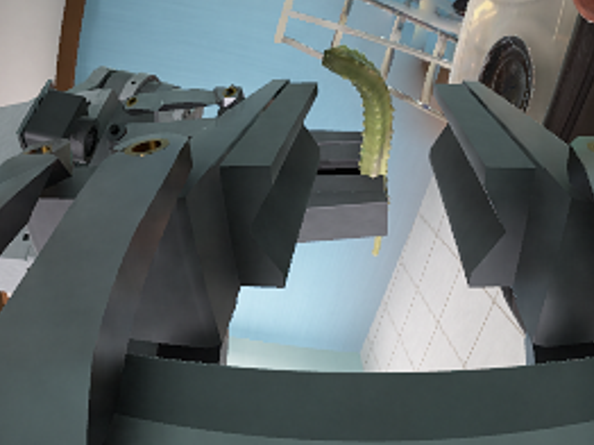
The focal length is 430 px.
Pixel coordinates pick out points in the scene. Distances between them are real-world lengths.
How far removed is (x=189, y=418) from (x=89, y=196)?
0.085 feet

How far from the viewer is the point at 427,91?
1.77 m

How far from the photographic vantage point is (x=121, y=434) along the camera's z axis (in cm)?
2.2

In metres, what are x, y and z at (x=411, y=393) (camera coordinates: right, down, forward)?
(0.006, 0.010, 0.024)

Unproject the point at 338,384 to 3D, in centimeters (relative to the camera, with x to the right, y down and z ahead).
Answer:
(0.2, 1.0, 2.5)

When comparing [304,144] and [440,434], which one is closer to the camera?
[440,434]

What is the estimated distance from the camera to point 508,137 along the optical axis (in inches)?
2.51

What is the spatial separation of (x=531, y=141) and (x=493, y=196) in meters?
0.01

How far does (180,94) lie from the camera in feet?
0.59

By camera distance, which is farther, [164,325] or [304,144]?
[304,144]

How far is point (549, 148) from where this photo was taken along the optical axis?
2.21 inches

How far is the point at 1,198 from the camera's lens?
42 millimetres

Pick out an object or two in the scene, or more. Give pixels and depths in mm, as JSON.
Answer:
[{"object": "step ladder", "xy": [445, 37], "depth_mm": 1678}]

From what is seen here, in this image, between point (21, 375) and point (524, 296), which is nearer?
point (21, 375)

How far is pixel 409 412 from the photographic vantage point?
23mm

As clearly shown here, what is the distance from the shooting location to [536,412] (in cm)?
2.1

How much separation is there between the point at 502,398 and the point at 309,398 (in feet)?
0.04

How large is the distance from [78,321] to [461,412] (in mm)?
23
